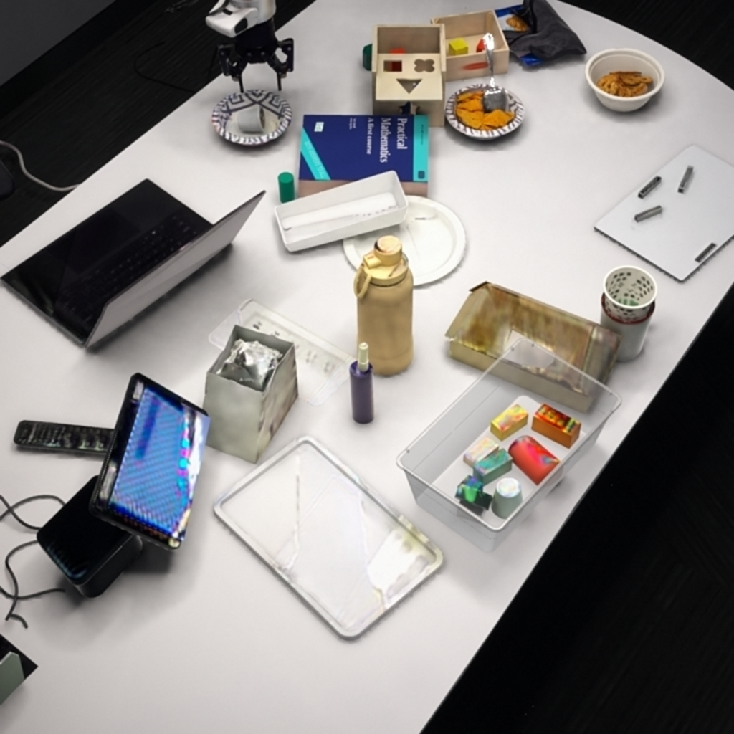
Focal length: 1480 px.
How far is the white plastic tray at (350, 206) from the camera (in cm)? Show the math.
True size ≈ 23.4 cm
Opposite edges: (281, 231), (404, 194)
Size in pixels = √((404 - 281)² + (231 - 194)²) = 128 px
Depth = focal length × true size / size in pixels = 1480 × 23.4 / 128 = 270.6 cm
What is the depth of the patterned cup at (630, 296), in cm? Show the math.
True size ≈ 9.3 cm
Opposite edges: (630, 266), (630, 320)
Size in pixels = 320 - 266 = 54 px
Depth = focal length × true size / size in pixels = 1480 × 9.3 / 54 = 254.9 cm
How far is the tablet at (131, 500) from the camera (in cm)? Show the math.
True size ≈ 34.7 cm
Opposite edges: (78, 589), (191, 402)
Size in pixels = √((191 - 78)² + (589 - 402)²) = 218 px
Depth = focal length × true size / size in pixels = 1480 × 34.7 / 218 = 235.6 cm
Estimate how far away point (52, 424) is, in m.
2.412
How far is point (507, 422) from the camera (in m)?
2.385
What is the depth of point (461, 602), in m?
2.217
